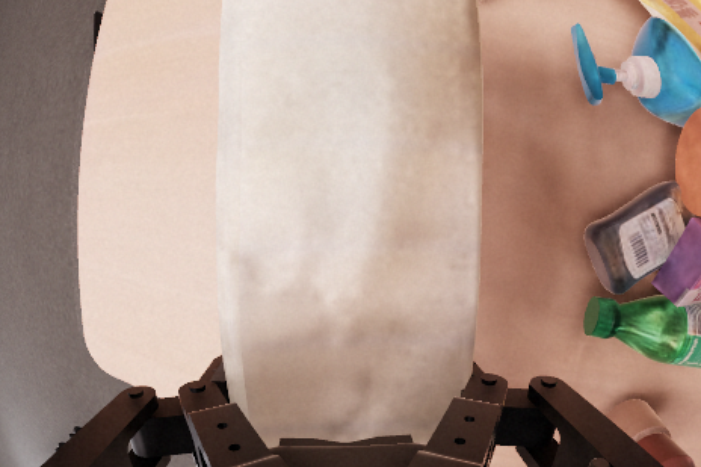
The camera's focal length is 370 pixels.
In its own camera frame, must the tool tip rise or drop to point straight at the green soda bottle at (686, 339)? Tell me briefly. Down, in the camera frame.
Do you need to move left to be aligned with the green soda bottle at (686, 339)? No.
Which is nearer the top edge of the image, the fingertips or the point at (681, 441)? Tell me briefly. The fingertips are nearer the top of the image than the point at (681, 441).
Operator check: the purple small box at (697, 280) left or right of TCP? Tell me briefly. Right, as far as I can tell.
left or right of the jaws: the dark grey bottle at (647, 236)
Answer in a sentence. Pretty sure it's right.
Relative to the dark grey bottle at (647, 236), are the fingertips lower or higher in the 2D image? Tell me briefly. The fingertips are lower in the 2D image.
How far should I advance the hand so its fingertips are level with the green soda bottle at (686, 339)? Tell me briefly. Approx. 47 mm.
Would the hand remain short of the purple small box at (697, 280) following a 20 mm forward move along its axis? Yes.
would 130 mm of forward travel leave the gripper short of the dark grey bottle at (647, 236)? No.
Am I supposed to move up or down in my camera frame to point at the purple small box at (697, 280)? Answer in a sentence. Go up.
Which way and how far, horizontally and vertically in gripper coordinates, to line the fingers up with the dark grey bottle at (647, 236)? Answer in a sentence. You'd move 237 mm right and 53 mm up.
